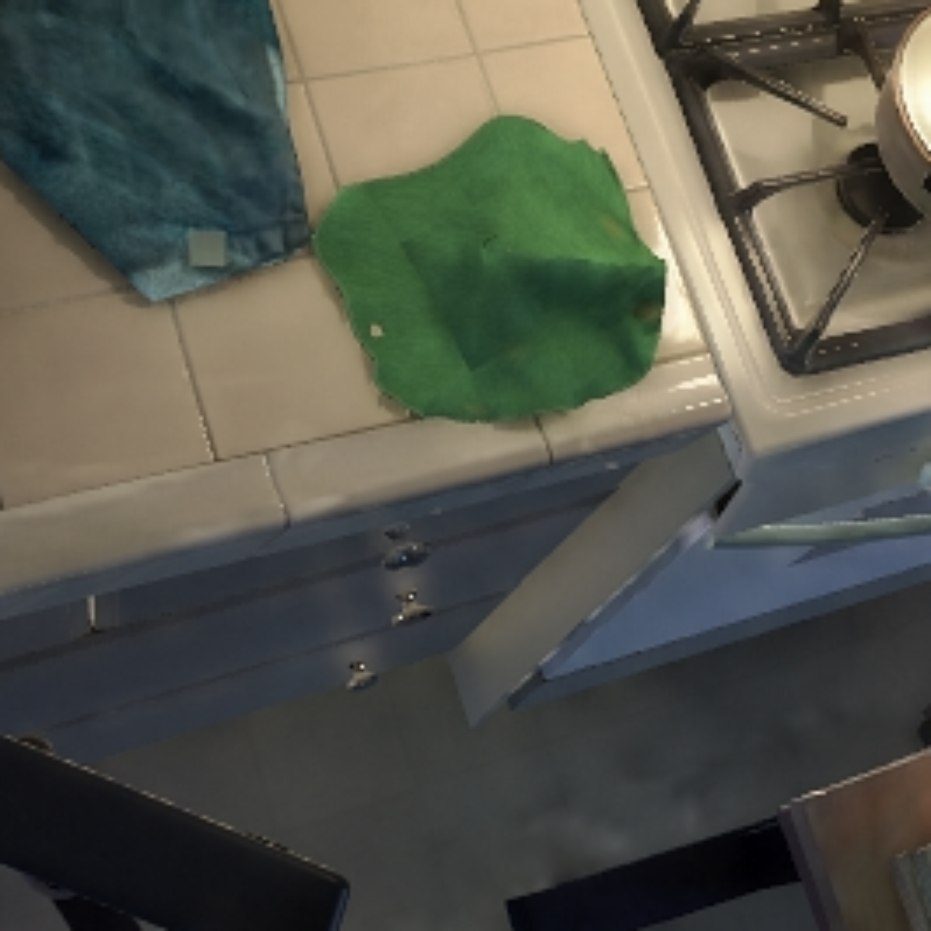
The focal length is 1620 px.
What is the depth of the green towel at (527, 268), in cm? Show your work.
Real size ≈ 18.5 cm
Edge pixels: (361, 346), (633, 219)
Size in the image = √((633 − 361)² + (346 − 219)²) = 300 px
Distance = focal length × real size / size in the image = 1620 × 18.5 / 300 = 99.9 cm
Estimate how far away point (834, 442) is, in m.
1.01
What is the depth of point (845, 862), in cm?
99.1
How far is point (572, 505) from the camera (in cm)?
117.3
